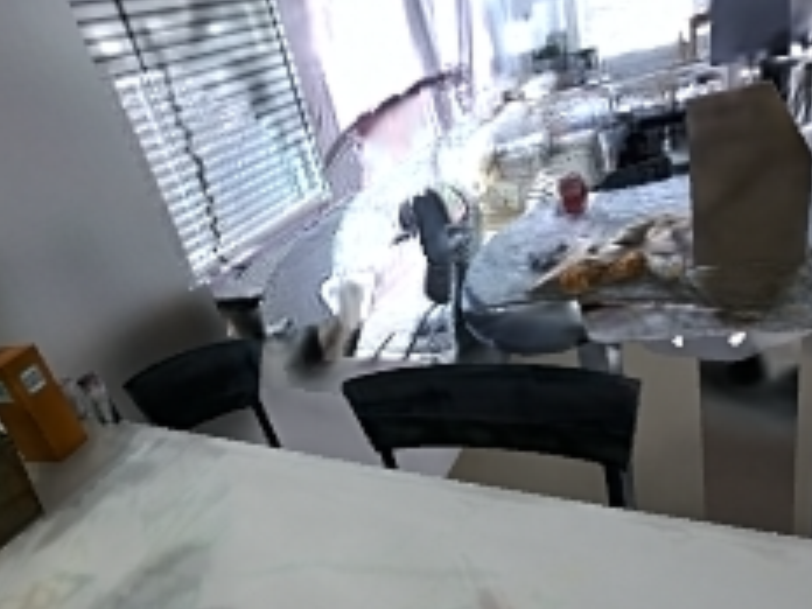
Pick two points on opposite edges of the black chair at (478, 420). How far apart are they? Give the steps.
Physical size ≈ 42.0 cm
Edges: (347, 402), (633, 443)
Apparent size = √((633 − 347)² + (443 − 402)²) = 289 px
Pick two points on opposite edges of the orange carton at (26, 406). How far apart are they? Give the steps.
Physical size ≈ 12.3 cm
Edges: (0, 423), (59, 386)
Apparent size = √((59 − 0)² + (423 − 386)²) = 70 px
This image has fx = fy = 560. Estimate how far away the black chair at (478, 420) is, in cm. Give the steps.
Depth = focal length × physical size ÷ apparent size = 560 × 42.0 ÷ 289 = 81.4 cm
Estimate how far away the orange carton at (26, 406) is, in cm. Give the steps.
Depth = focal length × physical size ÷ apparent size = 560 × 12.3 ÷ 70 = 98.4 cm
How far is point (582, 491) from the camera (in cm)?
178.3
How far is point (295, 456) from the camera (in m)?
0.836
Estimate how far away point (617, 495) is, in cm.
80.0
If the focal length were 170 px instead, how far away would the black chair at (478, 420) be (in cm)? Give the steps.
Depth = focal length × physical size ÷ apparent size = 170 × 42.0 ÷ 289 = 24.7 cm
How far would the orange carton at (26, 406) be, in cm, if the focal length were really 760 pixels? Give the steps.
Depth = focal length × physical size ÷ apparent size = 760 × 12.3 ÷ 70 = 133.5 cm
